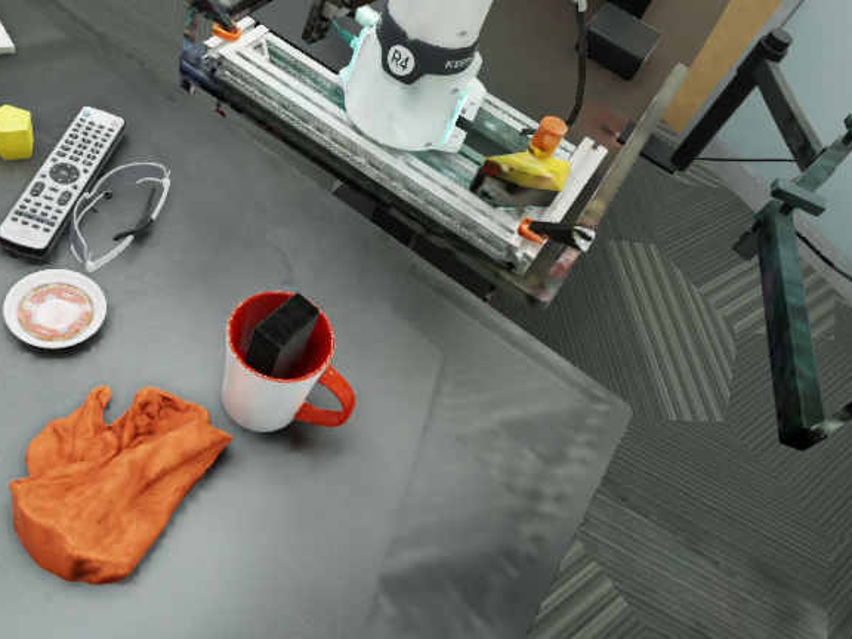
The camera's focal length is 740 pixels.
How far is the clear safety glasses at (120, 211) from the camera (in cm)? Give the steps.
Physical span ~ 6.9 cm
Edges: (96, 183), (139, 233)
Apparent span = sqrt((139 - 96)**2 + (233 - 183)**2) = 66 px
Depth = focal length * physical span / apparent span = 740 * 6.9 / 66 = 77.4 cm
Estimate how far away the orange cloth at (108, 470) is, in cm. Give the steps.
Physical span ~ 16.9 cm
Edges: (37, 564), (168, 392)
Apparent span = sqrt((168 - 37)**2 + (564 - 392)**2) = 216 px
Depth = focal length * physical span / apparent span = 740 * 16.9 / 216 = 57.9 cm
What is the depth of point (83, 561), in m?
0.557
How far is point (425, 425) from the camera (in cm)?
73.5
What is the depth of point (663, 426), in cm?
191.4
